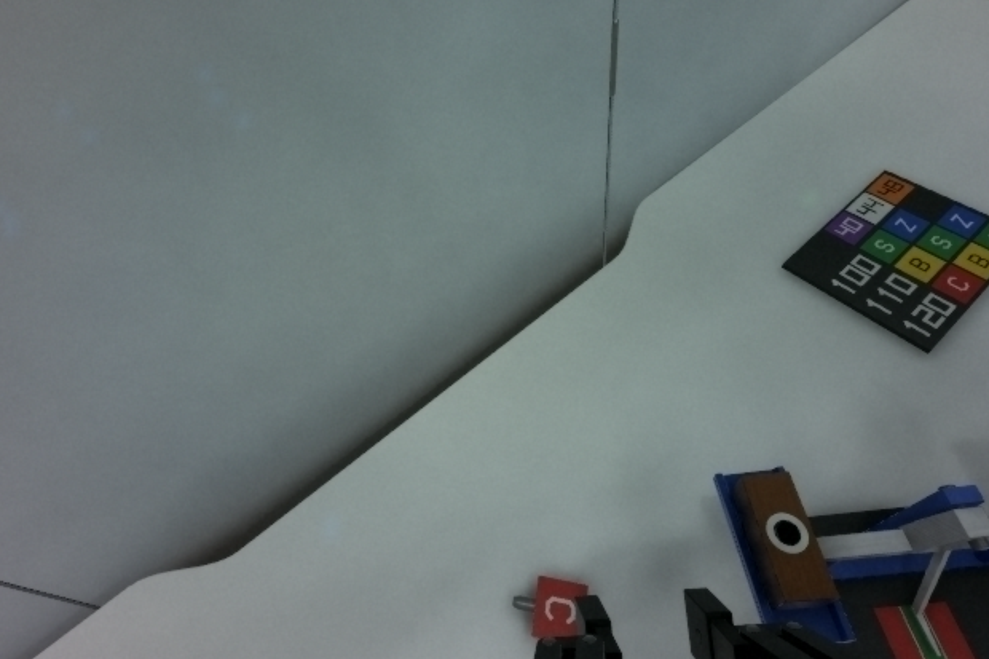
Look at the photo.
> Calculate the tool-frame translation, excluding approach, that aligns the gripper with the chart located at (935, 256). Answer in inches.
right by 9.5 in, then up by 5.6 in
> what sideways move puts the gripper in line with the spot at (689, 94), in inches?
right by 3.9 in
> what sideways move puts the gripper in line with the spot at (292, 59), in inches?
left by 4.6 in
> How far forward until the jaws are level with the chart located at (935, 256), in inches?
roughly 6.9 in
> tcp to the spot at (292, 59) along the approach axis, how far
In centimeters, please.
roughly 0.6 cm
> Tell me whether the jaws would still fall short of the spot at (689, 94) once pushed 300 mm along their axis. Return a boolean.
false
